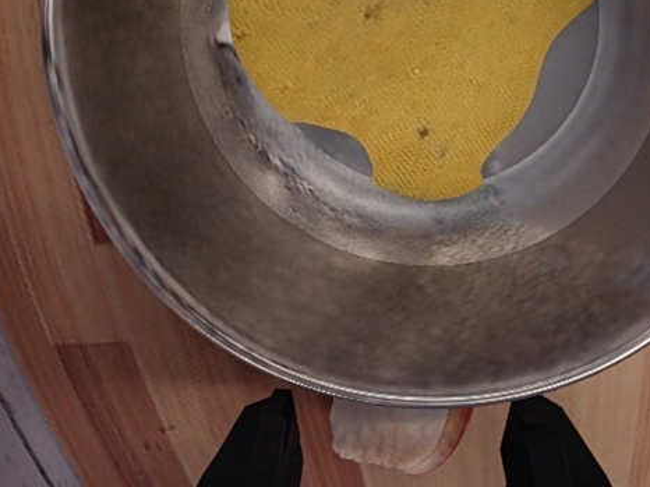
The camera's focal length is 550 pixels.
> Quick one: fingertip distance to the yellow cloth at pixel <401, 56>? A rough figure will do.
About 8 cm
> In your own frame, how far and which ways do you need to move to touch the spot at pixel <367, 57>? A rough figure will do.
1 cm left, 8 cm up and 3 cm forward
> What horizontal-and-vertical displacement aligns the gripper with the spot at pixel <594, 403>? A rough figure will do.
6 cm right and 2 cm down
> How far across, left or right, is the spot at pixel <176, 383> from the jaws? A rough figure will do.
7 cm left
> Looking down the gripper's axis, how far ahead of the tips is the spot at pixel <594, 403>? A rough figure will do.
About 2 cm
> i need the depth for the spot at pixel <176, 383>
A rough figure will do.
About 15 cm
